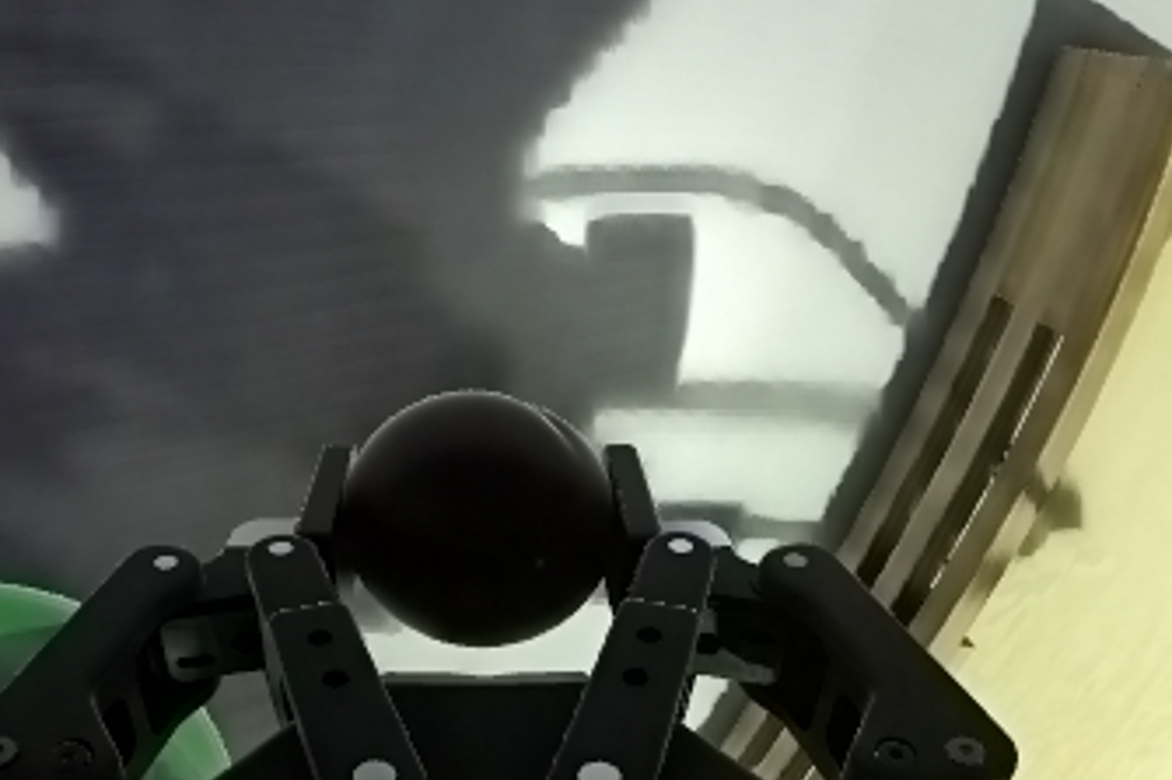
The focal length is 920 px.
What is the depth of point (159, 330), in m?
0.212
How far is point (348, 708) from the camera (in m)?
0.104
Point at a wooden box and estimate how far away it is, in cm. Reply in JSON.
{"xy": [1107, 435], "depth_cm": 21.9}
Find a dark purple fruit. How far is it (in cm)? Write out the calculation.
Location: (530, 515)
Edge pixels: (347, 519), (612, 519)
Size in the image = 612 - 347 = 265 px
Real size ≈ 4.9 cm
Depth = focal length · real size / size in the image = 920 · 4.9 / 265 = 17.0 cm
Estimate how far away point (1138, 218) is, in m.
0.153
